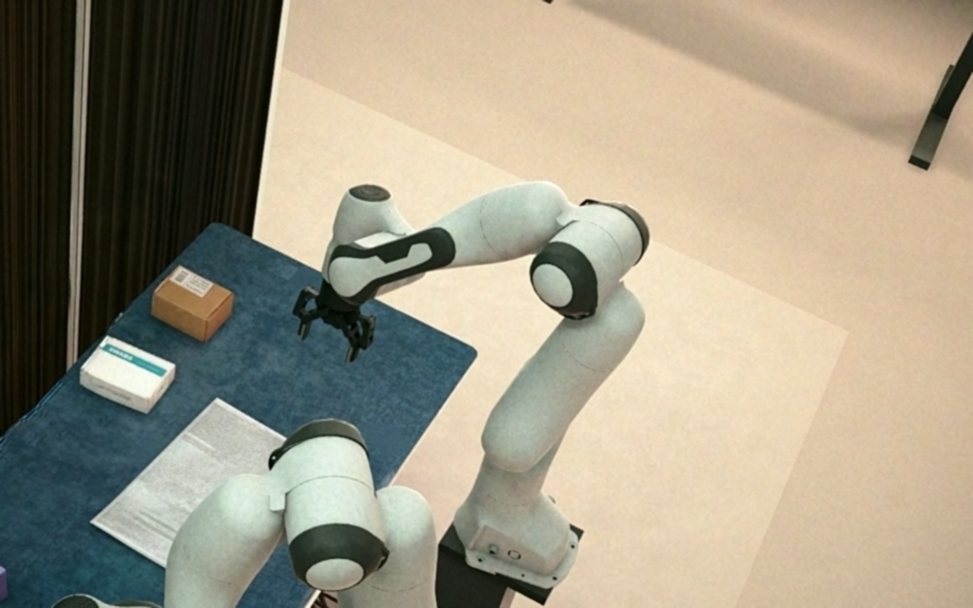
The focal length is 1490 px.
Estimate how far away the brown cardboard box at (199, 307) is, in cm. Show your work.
Actual size ≈ 14.1 cm
Opposite edges: (158, 286), (224, 320)
Size in the image = √((224 − 158)² + (320 − 286)²) = 74 px
Depth = focal length × actual size ÷ size in the image = 1490 × 14.1 ÷ 74 = 283.9 cm
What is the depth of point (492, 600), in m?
2.633
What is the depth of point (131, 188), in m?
2.875
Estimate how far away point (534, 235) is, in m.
2.173
